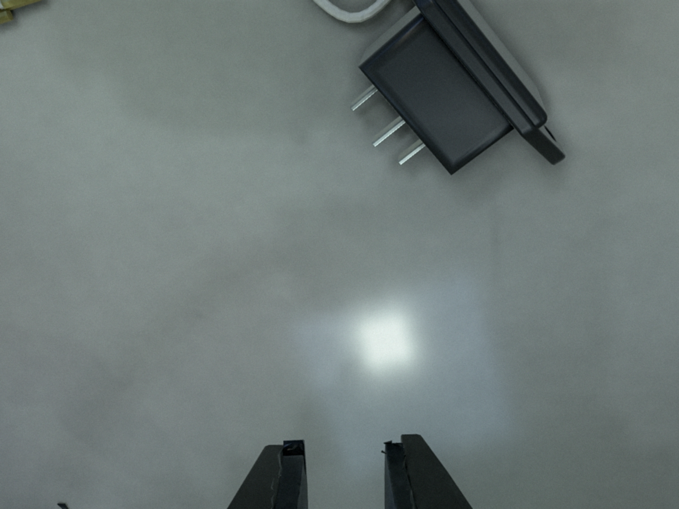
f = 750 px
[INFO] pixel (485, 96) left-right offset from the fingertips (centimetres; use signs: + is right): 2.5
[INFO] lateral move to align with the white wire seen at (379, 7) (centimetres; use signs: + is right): 0.8
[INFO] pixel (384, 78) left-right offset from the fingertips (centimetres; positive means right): 0.8
